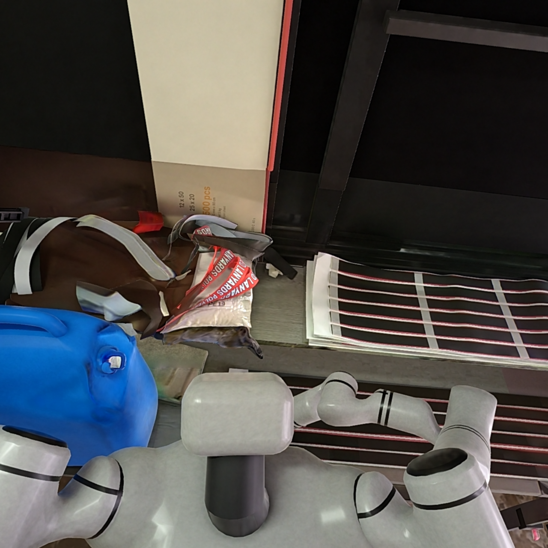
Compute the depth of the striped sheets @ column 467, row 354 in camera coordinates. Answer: ~84.3 cm
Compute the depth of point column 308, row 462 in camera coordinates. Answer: ~51.2 cm
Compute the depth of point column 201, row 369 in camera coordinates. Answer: ~107.6 cm
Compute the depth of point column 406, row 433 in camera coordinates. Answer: ~103.8 cm
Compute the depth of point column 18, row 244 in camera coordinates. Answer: ~76.9 cm
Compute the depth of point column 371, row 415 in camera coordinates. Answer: ~69.4 cm
